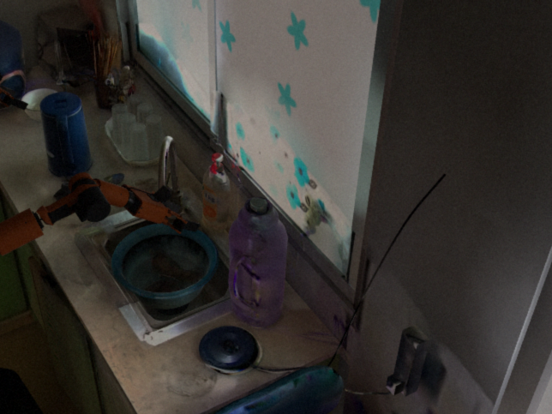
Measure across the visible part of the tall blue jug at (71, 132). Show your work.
Real span ≈ 13.8 cm
Opposite edges: (44, 137), (86, 130)
Span in the image = √((86 - 44)² + (137 - 130)²) = 43 px
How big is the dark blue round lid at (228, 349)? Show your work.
Real span ≈ 16.1 cm
Opposite edges: (199, 349), (258, 349)
Span in the image = 258 - 199 = 59 px
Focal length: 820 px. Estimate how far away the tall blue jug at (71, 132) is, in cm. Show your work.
Distance = focal length · real span / span in the image = 820 · 13.8 / 43 = 263.2 cm
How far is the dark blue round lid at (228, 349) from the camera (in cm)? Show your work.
Distance = focal length · real span / span in the image = 820 · 16.1 / 59 = 223.8 cm
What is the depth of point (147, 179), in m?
2.718
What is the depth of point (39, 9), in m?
3.179
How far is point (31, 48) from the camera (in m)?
3.261
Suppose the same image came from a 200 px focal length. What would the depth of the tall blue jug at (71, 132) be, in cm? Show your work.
Distance = focal length · real span / span in the image = 200 · 13.8 / 43 = 64.2 cm
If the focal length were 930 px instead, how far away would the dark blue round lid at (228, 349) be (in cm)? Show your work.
Distance = focal length · real span / span in the image = 930 · 16.1 / 59 = 253.8 cm
